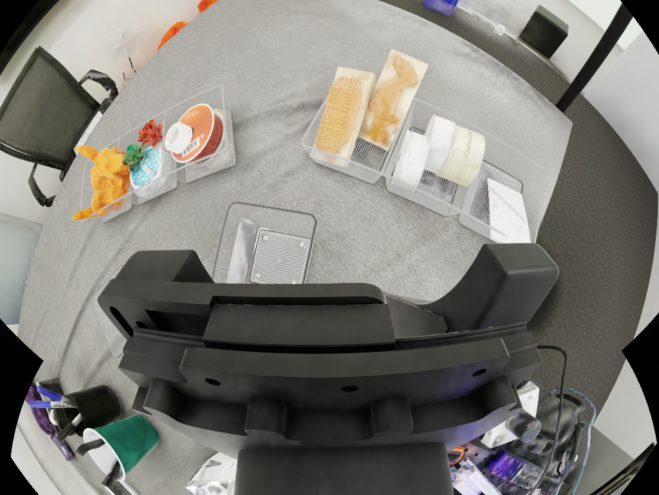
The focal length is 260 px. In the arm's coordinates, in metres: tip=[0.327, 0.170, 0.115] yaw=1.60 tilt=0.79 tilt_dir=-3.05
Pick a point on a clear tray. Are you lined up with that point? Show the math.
Clear tray: at (280, 254)
Spot straight below the gripper: (341, 291)
Gap right in the image ≈ -0.079 m
Gap up in the image ≈ 0.048 m
Image right, in the arm's axes = (cos(yaw), sin(yaw)) = (cos(1.60), sin(1.60)) = (-0.029, 1.000)
Image up, in the arm's axes = (-sin(yaw), cos(yaw)) = (-1.000, -0.029)
Move = gap right × image right + gap up × image up = -0.079 × (-0.029, 1.000) + 0.048 × (-1.000, -0.029) = (-0.046, -0.080) m
New position = tip + move = (0.327, 0.170) + (-0.046, -0.080) = (0.281, 0.090) m
Length of the move = √((-0.046)² + (-0.080)²) = 0.092 m
Lined up (within 0.02 m)? 0.092 ≥ 0.02, so no
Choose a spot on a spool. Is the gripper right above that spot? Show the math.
Spool: at (459, 142)
Spot straight below the gripper: (341, 291)
Gap right in the image ≈ 0.148 m
Gap up in the image ≈ 0.170 m
Image right, in the arm's axes = (cos(yaw), sin(yaw)) = (cos(1.60), sin(1.60)) = (-0.029, 1.000)
Image up, in the arm's axes = (-sin(yaw), cos(yaw)) = (-1.000, -0.029)
Move = gap right × image right + gap up × image up = 0.148 × (-0.029, 1.000) + 0.170 × (-1.000, -0.029) = (-0.174, 0.143) m
New position = tip + move = (0.327, 0.170) + (-0.174, 0.143) = (0.153, 0.313) m
Length of the move = √((-0.174)² + 0.143²) = 0.225 m
Lined up (within 0.02 m)? 0.225 ≥ 0.02, so no
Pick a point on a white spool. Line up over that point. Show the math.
White spool: at (418, 151)
Spot straight below the gripper: (341, 291)
Gap right in the image ≈ 0.093 m
Gap up in the image ≈ 0.153 m
Image right, in the arm's axes = (cos(yaw), sin(yaw)) = (cos(1.60), sin(1.60)) = (-0.029, 1.000)
Image up, in the arm's axes = (-sin(yaw), cos(yaw)) = (-1.000, -0.029)
Move = gap right × image right + gap up × image up = 0.093 × (-0.029, 1.000) + 0.153 × (-1.000, -0.029) = (-0.156, 0.089) m
New position = tip + move = (0.327, 0.170) + (-0.156, 0.089) = (0.171, 0.259) m
Length of the move = √((-0.156)² + 0.089²) = 0.180 m
Lined up before the move (within 0.02 m)? 0.180 ≥ 0.02, so no
